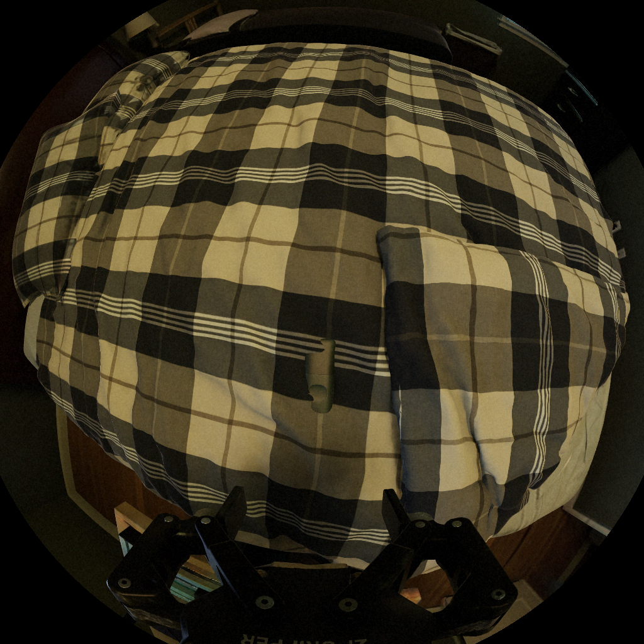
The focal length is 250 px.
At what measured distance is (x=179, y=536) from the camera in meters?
0.069

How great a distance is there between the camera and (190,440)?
0.350 metres

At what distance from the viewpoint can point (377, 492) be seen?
32.2 cm

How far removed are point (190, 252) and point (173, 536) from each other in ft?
1.417

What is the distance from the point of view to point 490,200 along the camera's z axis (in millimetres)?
379

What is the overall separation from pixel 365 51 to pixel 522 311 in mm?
927

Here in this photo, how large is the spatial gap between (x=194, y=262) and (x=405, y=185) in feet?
1.314

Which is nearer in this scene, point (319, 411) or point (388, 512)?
point (388, 512)

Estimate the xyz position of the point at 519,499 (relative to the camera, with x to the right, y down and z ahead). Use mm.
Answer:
(333, 300, 239)

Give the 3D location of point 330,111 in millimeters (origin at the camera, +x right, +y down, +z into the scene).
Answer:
(19, -468, 406)

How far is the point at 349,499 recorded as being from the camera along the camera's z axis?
0.314m

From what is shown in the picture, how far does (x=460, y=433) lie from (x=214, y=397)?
38.7 cm

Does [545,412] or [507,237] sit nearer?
[545,412]

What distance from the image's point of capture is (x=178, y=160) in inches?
17.12

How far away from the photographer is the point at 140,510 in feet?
2.989

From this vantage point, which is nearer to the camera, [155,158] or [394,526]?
[394,526]

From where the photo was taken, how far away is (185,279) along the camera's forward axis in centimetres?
38.9
